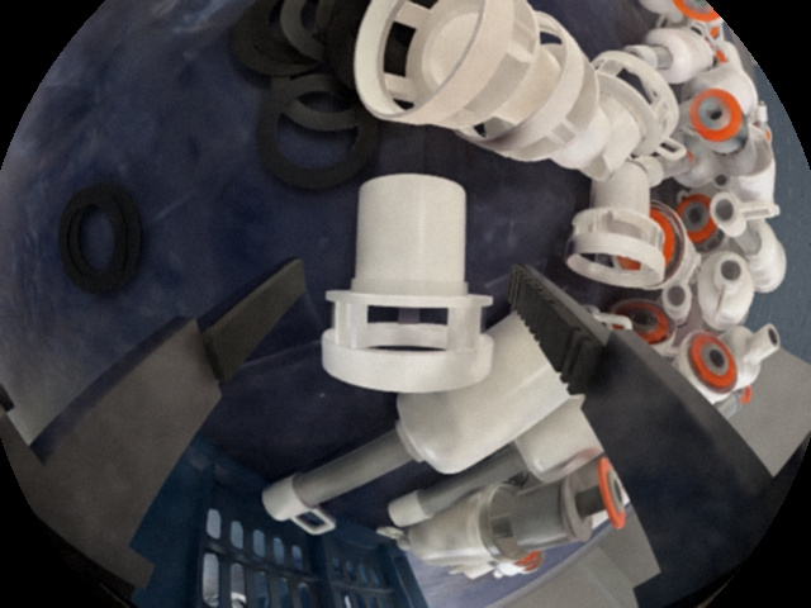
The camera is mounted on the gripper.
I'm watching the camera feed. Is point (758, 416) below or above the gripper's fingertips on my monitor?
In the image, point (758, 416) is below the gripper's fingertips.

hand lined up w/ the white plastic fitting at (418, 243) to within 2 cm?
yes

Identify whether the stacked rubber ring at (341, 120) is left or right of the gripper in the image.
left

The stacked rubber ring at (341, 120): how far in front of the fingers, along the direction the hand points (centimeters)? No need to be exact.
Close to 7 cm.

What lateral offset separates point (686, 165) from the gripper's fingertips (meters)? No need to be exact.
Looks like 0.31 m to the right.

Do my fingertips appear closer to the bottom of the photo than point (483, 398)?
No.

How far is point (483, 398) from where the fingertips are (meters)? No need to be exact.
Point (483, 398) is 0.09 m away.

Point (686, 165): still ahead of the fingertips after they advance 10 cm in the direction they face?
yes

